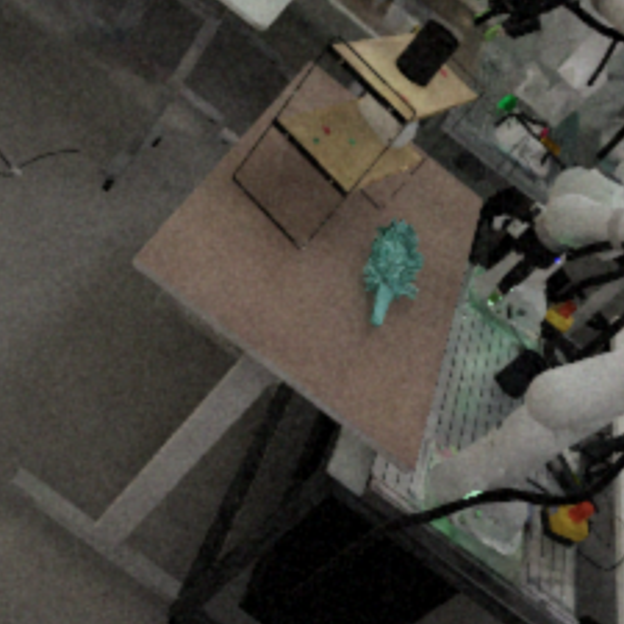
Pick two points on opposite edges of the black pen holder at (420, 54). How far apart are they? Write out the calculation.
True size ≈ 12.9 cm
Opposite edges: (406, 77), (448, 28)
Size in the image = √((448 - 406)² + (77 - 28)²) = 65 px
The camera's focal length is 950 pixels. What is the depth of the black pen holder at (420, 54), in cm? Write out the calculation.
Distance from the camera = focal length · true size / size in the image = 950 · 12.9 / 65 = 188.5 cm
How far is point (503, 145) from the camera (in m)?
3.293
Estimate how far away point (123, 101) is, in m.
3.593
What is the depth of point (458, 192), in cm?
252.6
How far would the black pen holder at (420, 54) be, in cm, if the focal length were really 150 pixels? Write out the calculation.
Distance from the camera = focal length · true size / size in the image = 150 · 12.9 / 65 = 29.8 cm
